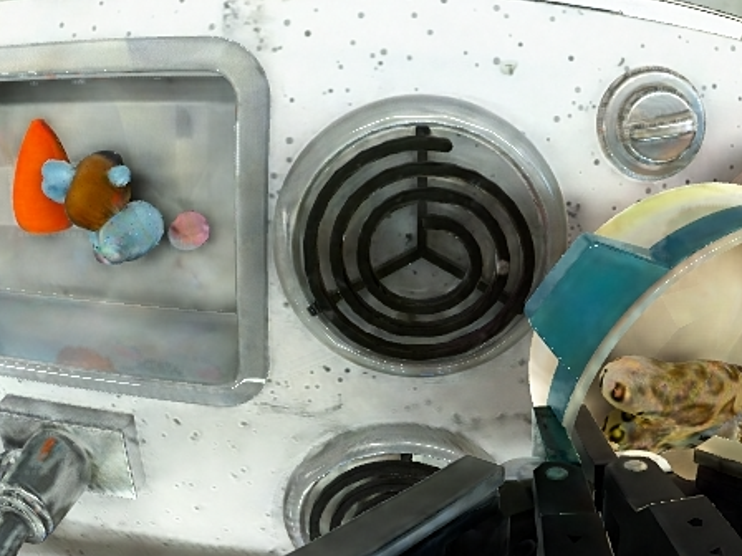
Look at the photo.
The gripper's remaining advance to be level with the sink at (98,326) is 6.4 in.
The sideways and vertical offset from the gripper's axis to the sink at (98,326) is 9.4 in left and 0.7 in down.
